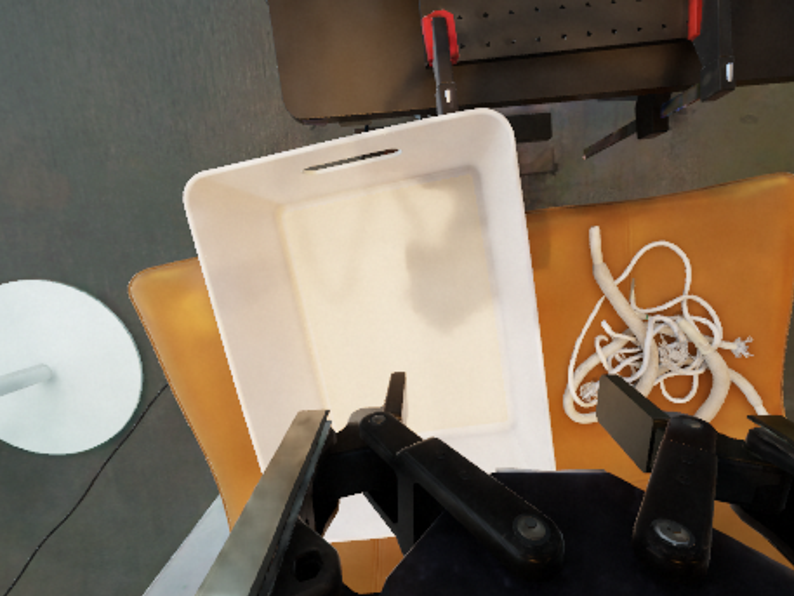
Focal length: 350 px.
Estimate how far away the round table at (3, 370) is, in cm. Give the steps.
Real size ≈ 53.0 cm
Edge pixels: (0, 439), (8, 283)
Size in pixels = √((8 − 0)² + (439 − 283)²) = 156 px
Distance from the camera = focal length × real size ÷ size in pixels = 350 × 53.0 ÷ 156 = 118.9 cm
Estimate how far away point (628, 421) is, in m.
0.131
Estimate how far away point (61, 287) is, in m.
1.123
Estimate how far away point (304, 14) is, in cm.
34.3
